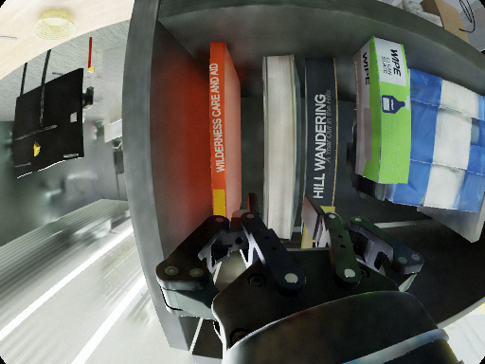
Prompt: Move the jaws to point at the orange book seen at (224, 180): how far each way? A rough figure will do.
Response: Left 5 cm; up 1 cm.

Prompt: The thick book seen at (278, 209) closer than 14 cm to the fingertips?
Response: Yes.

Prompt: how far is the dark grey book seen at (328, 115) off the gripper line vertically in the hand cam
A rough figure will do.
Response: Up 8 cm.

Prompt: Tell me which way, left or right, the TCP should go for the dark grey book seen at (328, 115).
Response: Right.

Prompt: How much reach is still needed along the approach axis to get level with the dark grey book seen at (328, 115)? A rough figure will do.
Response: 6 cm.

